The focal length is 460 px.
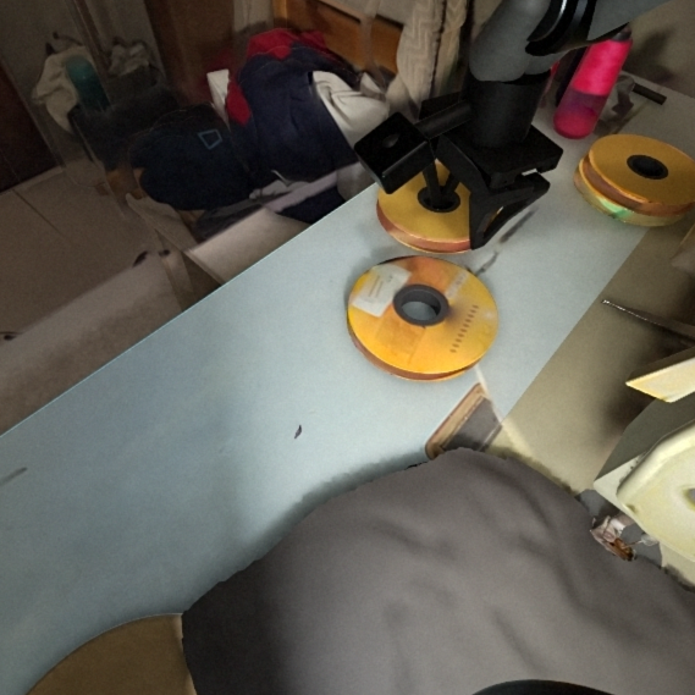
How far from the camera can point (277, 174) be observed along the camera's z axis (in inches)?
33.59

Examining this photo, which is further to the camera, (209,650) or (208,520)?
(208,520)

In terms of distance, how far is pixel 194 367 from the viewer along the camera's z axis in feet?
1.135

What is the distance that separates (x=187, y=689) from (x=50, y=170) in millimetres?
1881

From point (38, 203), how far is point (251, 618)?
1.781m

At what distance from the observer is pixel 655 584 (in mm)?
271

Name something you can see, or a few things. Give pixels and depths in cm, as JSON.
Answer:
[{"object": "pink thread cone", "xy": [573, 112], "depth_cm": 52.2}, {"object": "dark garment", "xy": [194, 148], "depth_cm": 89.0}, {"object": "ribbon spool", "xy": [624, 163], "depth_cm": 47.2}]

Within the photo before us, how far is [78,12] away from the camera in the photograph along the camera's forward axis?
1.370 metres

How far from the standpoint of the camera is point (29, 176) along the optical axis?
1.591 meters

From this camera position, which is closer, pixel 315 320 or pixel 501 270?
pixel 315 320

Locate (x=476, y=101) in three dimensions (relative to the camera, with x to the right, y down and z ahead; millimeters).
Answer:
(90, -170, 313)

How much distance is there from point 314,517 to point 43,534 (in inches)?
6.38

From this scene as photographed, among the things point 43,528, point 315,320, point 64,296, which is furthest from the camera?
point 64,296

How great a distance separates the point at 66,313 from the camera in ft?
4.350

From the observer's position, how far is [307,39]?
89.9 cm

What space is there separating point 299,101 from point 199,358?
2.134ft

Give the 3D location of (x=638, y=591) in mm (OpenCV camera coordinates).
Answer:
(170, 143, 268)

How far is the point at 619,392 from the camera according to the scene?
352mm
